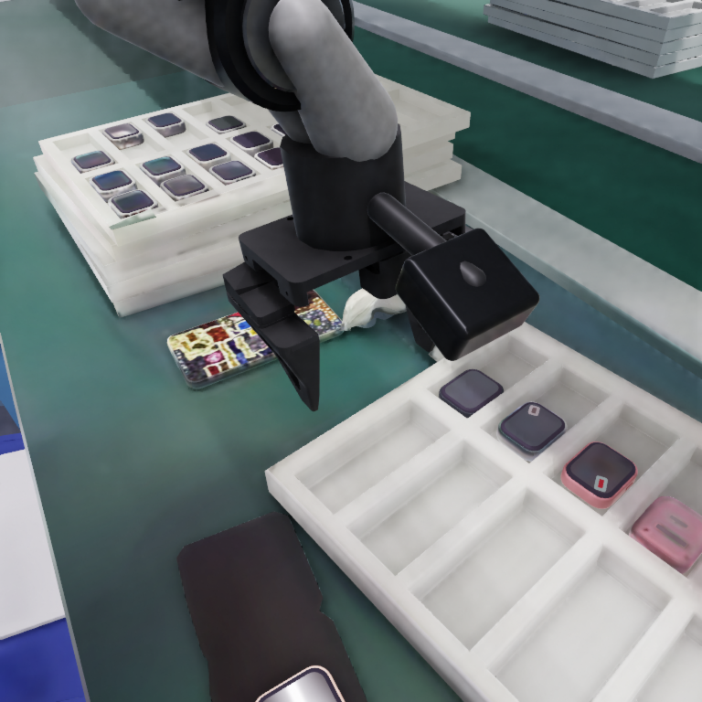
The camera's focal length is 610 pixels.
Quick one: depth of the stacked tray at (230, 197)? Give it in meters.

0.650

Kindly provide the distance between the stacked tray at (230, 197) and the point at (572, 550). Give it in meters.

0.474

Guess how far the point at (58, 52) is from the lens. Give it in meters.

1.419

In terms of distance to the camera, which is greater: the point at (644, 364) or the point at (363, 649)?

point at (644, 364)

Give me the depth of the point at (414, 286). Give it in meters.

0.239

